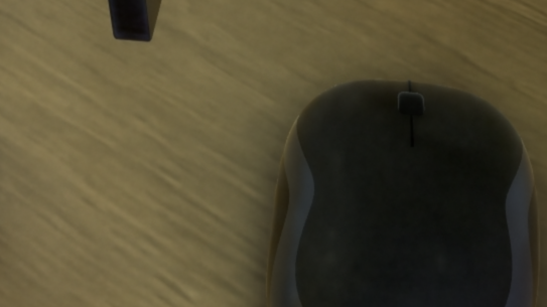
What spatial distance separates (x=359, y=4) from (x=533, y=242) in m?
0.115

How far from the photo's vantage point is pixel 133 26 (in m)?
0.234

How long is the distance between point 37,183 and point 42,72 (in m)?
0.041

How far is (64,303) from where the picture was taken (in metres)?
0.293

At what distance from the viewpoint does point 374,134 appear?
0.281 m

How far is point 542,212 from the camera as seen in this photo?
31.0 cm

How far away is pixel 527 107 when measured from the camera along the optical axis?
13.20 inches

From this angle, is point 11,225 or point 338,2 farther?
point 338,2

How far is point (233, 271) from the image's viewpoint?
0.299 meters

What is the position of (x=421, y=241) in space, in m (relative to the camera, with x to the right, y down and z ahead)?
(0.030, 0.018, 0.258)

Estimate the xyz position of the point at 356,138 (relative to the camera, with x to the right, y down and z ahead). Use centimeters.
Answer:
(1.8, -0.3, 28.2)

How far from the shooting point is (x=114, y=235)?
307 millimetres

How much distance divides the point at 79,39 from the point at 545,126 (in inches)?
5.18

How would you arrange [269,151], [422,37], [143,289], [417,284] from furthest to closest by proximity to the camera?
[422,37] → [269,151] → [143,289] → [417,284]

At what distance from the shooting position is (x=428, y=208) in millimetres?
263

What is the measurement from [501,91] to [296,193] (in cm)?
8.6

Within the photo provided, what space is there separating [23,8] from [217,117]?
0.074m

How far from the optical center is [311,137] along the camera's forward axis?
29.0cm

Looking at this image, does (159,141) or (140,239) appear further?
(159,141)

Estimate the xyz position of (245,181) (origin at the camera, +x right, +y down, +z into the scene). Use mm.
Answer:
(-7, 7, 319)

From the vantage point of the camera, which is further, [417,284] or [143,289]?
[143,289]

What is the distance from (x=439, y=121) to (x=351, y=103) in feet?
0.072

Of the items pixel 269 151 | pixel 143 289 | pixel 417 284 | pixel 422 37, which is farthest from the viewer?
pixel 422 37
